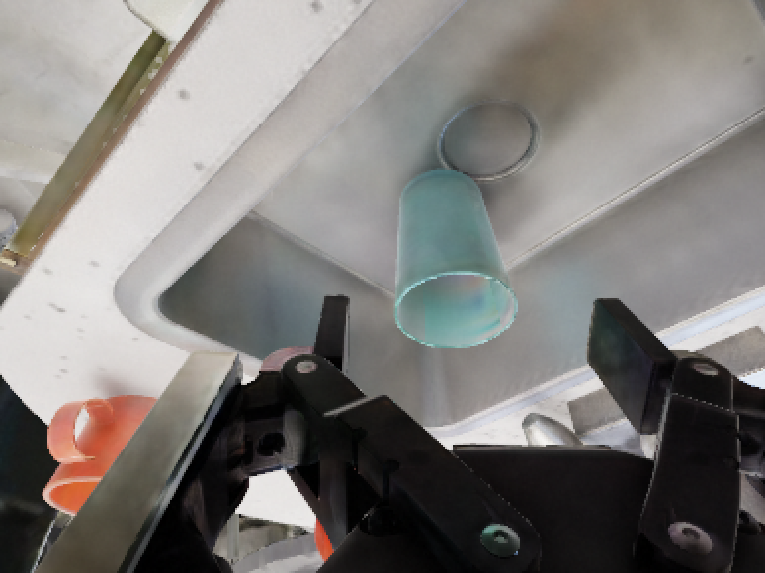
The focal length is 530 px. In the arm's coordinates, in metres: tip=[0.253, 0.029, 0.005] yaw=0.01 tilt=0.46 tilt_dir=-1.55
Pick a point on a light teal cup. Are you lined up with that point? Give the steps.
Light teal cup: pixel (431, 301)
Going straight down, the gripper lands at: (442, 141)
Error right in the picture ≈ -0.004 m
Error up in the picture ≈ -0.052 m
Picture right, in the arm's axes = (cos(yaw), sin(yaw)) = (cos(0.01), sin(0.01)) = (1.000, 0.010)
Picture up, in the arm's axes = (-sin(yaw), cos(yaw)) = (-0.010, 1.000)
Move = error right × picture right + error up × picture up = -0.004 × (1.000, 0.010) + (-0.052) × (-0.010, 1.000) = (-0.003, -0.052) m
Target = tip + move = (0.253, 0.029) + (-0.003, -0.052) = (0.250, -0.023) m
Length of the move = √((-0.003)² + (-0.052)²) = 0.052 m
Lined up (within 0.02 m)? 0.052 ≥ 0.02, so no
